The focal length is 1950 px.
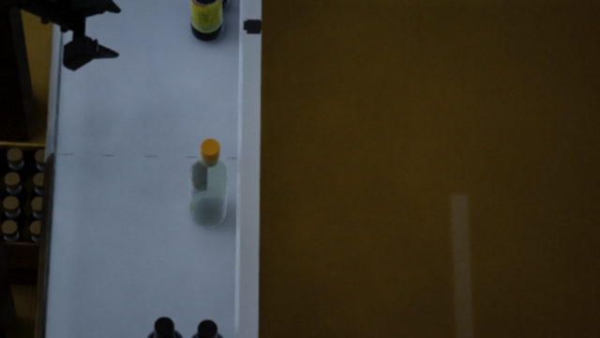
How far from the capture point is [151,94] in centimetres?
368.6

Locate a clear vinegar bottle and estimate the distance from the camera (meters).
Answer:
(205,178), 3.405 meters

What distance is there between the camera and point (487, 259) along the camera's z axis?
15.886 ft

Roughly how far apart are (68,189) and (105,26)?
35.6 cm

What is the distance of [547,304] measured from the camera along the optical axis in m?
4.793

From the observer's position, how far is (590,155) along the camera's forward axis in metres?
4.993

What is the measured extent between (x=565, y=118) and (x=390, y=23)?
52.7 cm

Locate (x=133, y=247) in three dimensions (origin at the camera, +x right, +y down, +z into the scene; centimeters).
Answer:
(-30.2, 14.2, 353.7)

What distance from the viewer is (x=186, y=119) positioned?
3.664m

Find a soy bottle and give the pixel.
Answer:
(209, 30)

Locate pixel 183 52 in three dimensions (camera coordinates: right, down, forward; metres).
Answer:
(-0.224, -0.224, 3.732)

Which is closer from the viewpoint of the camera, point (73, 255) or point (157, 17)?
point (73, 255)

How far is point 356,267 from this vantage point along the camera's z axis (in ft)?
15.797

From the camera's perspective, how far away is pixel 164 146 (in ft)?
11.927

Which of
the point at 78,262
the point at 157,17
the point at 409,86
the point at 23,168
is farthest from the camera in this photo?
the point at 409,86

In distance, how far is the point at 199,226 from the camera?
356.2 centimetres

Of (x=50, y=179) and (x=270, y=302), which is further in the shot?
(x=270, y=302)

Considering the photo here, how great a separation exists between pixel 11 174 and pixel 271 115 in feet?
2.424

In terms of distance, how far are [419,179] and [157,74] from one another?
1373 millimetres
